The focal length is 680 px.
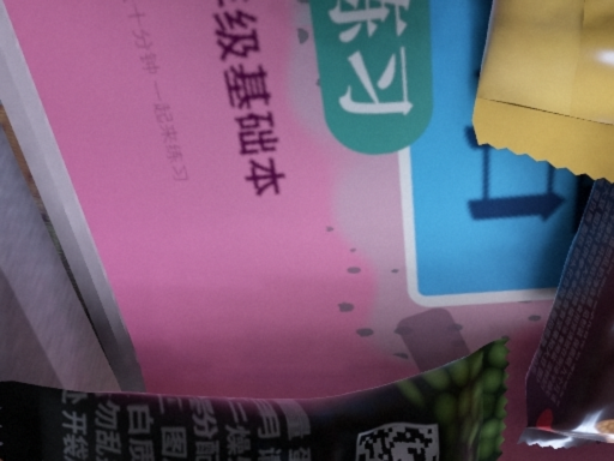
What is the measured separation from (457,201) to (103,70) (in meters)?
0.068

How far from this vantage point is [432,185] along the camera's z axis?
126mm

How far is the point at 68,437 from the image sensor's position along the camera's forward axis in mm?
87

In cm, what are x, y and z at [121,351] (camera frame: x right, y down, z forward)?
(-4.4, 2.8, 15.9)

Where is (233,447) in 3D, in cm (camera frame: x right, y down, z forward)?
(-0.9, 2.8, 8.7)

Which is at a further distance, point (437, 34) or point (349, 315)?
point (349, 315)

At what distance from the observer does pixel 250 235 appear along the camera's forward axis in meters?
0.134

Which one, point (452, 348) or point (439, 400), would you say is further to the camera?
point (452, 348)

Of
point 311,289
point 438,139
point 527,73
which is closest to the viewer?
point 527,73

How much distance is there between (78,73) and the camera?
0.117 metres

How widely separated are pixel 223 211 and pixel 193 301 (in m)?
0.025

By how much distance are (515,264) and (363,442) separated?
2.20 inches

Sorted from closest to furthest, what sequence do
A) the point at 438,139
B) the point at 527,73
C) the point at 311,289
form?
the point at 527,73, the point at 438,139, the point at 311,289

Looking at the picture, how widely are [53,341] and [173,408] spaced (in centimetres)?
6.5

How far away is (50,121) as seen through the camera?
12.3cm

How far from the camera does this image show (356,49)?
0.112 metres

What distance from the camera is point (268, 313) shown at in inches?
5.74

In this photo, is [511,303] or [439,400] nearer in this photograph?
[439,400]

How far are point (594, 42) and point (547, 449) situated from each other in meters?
0.102

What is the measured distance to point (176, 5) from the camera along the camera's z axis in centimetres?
11.0

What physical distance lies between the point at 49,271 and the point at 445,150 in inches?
3.37

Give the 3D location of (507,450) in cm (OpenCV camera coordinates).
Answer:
(4.6, 5.1, 15.5)

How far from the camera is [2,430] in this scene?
8.7 cm
